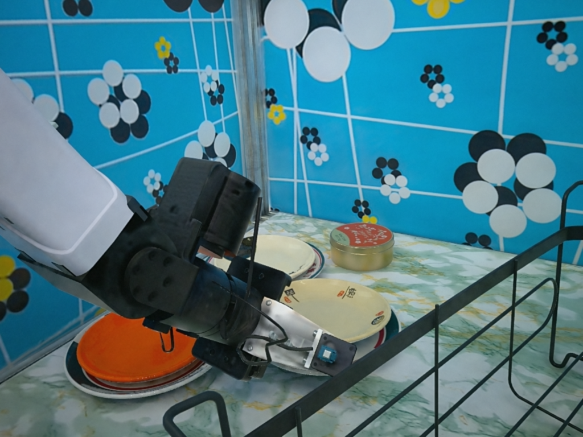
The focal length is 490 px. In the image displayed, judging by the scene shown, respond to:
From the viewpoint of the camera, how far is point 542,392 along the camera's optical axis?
0.478m

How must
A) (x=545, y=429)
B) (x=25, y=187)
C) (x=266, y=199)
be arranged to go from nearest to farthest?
(x=25, y=187) < (x=545, y=429) < (x=266, y=199)

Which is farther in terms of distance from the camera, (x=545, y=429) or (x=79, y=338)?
(x=79, y=338)

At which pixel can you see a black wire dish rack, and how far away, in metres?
(449, 308), 0.351 metres

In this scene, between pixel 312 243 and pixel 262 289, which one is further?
pixel 312 243

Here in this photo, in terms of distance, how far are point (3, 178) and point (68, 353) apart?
36.1 cm

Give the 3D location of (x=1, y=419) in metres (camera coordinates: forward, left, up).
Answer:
(0.474, 0.282, -0.195)

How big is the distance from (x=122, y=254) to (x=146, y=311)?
45 mm

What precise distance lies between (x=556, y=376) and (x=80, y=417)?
18.80 inches

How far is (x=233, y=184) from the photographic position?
37.8 cm

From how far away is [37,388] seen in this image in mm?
513

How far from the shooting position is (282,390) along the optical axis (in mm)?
496

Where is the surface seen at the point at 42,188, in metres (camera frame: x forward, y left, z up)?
(0.248, 0.127, 0.015)

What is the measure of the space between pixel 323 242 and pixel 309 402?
0.563 m

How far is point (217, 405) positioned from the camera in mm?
225

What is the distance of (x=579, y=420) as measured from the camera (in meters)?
0.444

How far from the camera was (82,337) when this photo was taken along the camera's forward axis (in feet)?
1.800

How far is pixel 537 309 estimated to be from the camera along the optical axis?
61.2 cm
